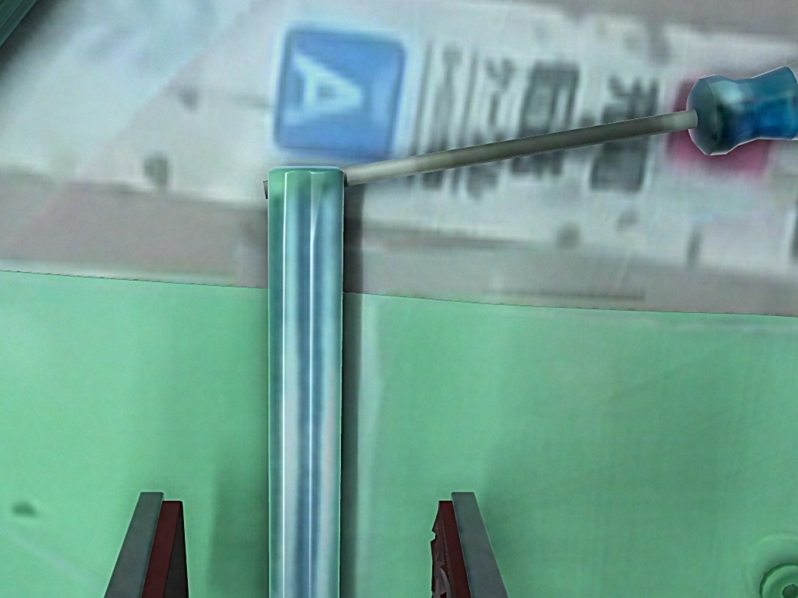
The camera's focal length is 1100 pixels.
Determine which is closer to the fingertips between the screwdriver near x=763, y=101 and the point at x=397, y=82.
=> point at x=397, y=82
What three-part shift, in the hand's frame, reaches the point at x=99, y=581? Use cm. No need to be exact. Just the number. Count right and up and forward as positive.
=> [-4, -2, +2]
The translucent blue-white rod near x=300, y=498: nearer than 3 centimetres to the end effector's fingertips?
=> Yes
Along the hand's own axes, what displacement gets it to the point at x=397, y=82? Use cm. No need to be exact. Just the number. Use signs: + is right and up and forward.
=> [+1, +6, +4]
